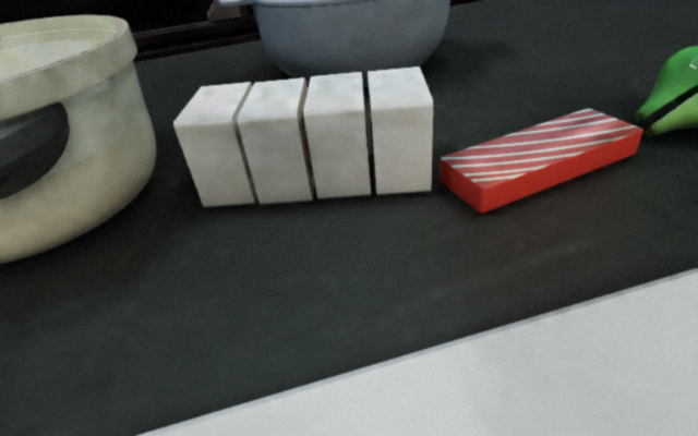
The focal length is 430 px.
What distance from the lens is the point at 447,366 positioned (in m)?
0.097

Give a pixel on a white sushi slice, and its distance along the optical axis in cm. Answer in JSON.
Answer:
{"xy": [341, 147], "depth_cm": 15.2}

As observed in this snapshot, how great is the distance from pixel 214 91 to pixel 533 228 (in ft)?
0.427

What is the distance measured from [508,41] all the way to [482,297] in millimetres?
251

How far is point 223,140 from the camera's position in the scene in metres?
0.151

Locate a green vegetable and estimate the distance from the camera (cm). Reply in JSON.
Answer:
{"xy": [680, 117], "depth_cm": 17.0}

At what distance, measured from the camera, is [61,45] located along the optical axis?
0.200m

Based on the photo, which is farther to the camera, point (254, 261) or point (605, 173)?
point (605, 173)

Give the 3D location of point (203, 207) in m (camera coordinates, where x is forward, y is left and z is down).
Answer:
(0.172, 0.059, -0.004)

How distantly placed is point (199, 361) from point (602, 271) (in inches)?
4.58

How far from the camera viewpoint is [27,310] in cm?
13.5

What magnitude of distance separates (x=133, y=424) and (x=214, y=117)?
3.79 inches

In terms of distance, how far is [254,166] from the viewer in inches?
6.15

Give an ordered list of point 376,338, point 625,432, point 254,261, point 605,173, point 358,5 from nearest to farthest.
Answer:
point 625,432 → point 376,338 → point 254,261 → point 605,173 → point 358,5

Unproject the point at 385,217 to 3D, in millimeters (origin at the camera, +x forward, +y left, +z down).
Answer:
(155, -13, 0)

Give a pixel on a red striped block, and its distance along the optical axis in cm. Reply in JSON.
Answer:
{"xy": [482, 167], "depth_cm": 15.4}

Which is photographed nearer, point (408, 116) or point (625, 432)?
point (625, 432)

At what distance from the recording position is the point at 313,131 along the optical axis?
14.9 centimetres

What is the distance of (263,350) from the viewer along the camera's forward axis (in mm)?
114

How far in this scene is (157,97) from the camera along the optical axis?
28.4 cm
